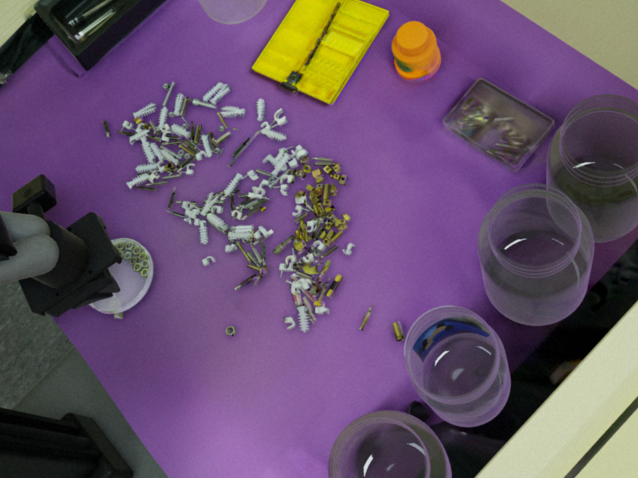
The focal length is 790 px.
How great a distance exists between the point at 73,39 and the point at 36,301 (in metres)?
0.42

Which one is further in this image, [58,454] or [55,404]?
[55,404]

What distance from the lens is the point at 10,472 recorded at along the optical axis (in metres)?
1.24

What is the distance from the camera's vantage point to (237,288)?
895 millimetres

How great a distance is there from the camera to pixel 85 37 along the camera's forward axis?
3.536ft

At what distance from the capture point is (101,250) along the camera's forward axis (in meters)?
0.80

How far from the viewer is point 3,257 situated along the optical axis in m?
0.71

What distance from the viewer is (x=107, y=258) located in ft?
2.61

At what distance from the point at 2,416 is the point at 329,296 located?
692mm

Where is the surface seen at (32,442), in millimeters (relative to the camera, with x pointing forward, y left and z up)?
(1263, 453, -321)

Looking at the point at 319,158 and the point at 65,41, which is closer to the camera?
the point at 319,158

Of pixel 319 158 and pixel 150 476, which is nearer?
pixel 319 158

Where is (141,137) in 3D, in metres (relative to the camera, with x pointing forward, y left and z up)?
(0.996, 0.224, 0.128)

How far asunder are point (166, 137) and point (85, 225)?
0.21 metres

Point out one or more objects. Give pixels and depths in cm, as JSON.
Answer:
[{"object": "clear jar", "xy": [536, 221], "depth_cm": 79.7}, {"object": "yellow box", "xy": [329, 55], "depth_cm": 95.9}]

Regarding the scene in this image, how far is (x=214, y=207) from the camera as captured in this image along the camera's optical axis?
36.86 inches

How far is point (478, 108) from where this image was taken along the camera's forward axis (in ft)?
2.91

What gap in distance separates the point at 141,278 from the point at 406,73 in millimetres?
393
